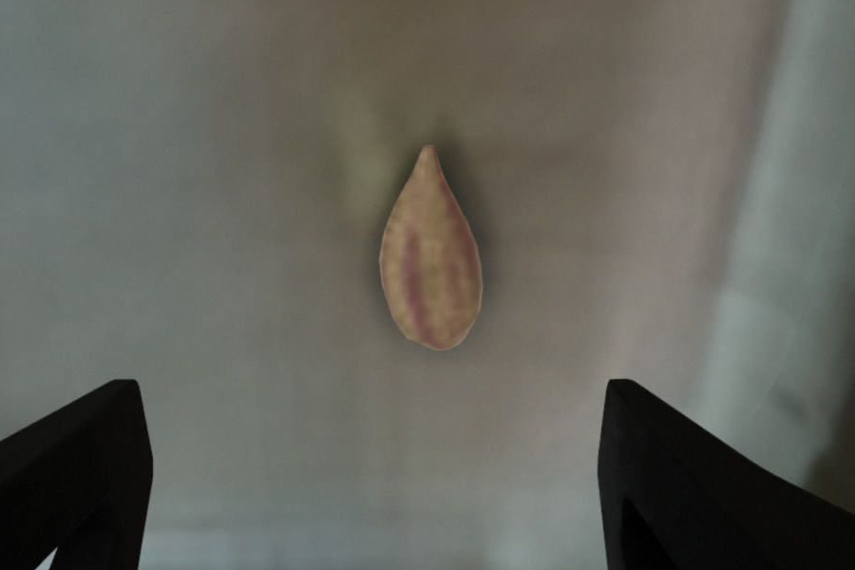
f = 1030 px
Q: How far is the garlic clove at [439, 272] from the end of the gripper fingers?
A: It measures 4.2 cm.
Q: In 3D, how far are the fingertips from the spot at pixel [555, 73]?
A: approx 6.2 cm
Q: Is the spot at pixel [672, 227] on the left or right of the gripper as seen in the photo?
A: My answer: right.
Q: Tool tip moves 3 cm along its heading. Still short of the spot at pixel [672, 227] afterwards?
A: Yes
